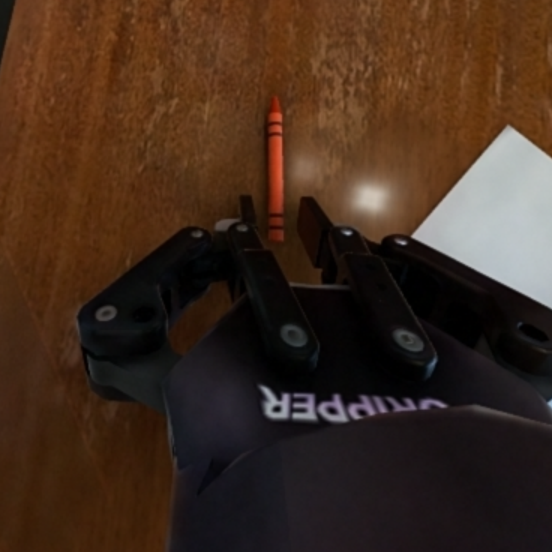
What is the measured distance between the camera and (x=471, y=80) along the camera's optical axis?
188mm

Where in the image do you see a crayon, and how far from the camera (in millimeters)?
(275, 134), 161 millimeters

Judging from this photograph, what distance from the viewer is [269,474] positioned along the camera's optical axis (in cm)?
4.4

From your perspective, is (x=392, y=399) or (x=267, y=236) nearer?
(x=392, y=399)

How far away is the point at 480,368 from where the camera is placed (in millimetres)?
89

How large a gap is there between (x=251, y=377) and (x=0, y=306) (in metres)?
0.173

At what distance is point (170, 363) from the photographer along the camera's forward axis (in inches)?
3.14

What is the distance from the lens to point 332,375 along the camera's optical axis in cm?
7.8

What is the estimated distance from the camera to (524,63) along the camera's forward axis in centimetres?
19.3

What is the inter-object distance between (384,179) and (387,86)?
5.9cm

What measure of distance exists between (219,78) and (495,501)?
19.3 centimetres

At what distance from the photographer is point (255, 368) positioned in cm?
7.6

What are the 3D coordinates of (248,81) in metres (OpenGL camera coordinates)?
(-0.019, 0.123, -0.160)

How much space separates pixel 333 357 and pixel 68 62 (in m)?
0.214

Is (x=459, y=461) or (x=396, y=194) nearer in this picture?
(x=459, y=461)

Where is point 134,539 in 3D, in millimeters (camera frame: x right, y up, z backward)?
(-81, -129, -188)

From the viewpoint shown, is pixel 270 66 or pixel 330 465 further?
pixel 270 66

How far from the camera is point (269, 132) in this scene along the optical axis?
0.163 meters
